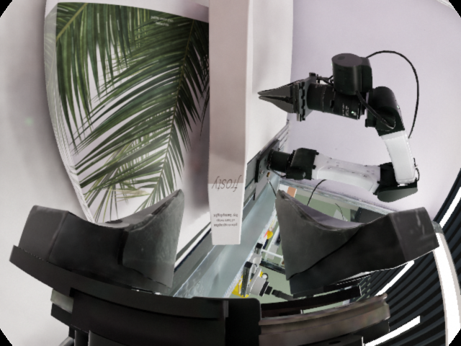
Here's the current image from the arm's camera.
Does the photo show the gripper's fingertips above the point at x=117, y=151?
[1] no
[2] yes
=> 1
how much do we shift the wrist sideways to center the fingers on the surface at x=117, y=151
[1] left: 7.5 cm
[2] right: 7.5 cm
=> 1
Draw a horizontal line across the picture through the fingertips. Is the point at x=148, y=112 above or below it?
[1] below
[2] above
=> 2
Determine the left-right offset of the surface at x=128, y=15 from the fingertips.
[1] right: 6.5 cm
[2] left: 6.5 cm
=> 2
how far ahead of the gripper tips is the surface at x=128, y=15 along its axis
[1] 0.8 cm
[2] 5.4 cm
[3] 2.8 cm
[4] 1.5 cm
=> 2
